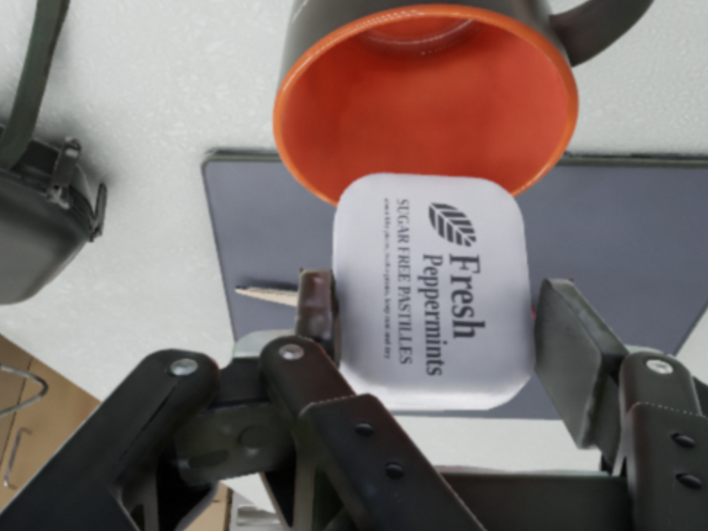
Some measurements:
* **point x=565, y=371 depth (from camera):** 15.3 cm
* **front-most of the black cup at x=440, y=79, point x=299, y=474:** point x=299, y=474
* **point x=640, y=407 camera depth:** 10.8 cm
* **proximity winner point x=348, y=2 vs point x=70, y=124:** point x=348, y=2
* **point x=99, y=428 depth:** 10.0 cm
